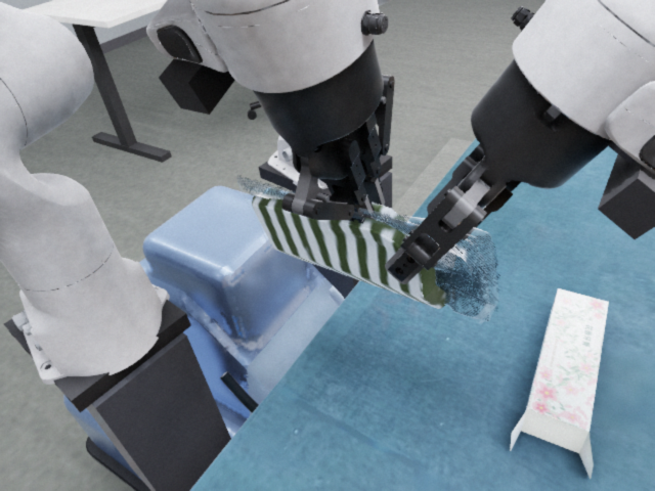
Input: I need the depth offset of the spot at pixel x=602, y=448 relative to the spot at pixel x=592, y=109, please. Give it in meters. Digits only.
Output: 0.256
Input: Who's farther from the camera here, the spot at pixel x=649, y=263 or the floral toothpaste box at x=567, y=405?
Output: spot at pixel x=649, y=263
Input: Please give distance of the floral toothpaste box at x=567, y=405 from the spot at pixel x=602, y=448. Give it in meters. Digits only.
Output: 0.062
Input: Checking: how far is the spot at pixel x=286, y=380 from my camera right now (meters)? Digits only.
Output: 0.596
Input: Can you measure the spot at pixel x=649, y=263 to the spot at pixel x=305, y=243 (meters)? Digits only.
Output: 0.540
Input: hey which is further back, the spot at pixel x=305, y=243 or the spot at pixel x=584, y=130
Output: spot at pixel x=305, y=243
